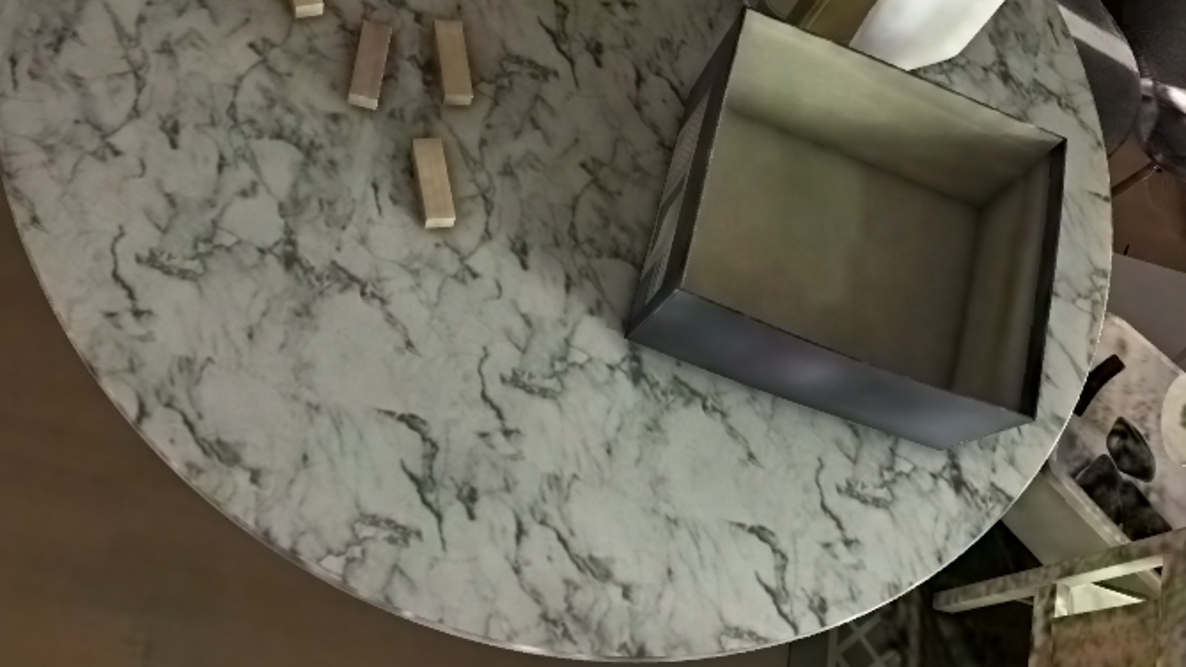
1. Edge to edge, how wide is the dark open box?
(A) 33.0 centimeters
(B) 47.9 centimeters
A
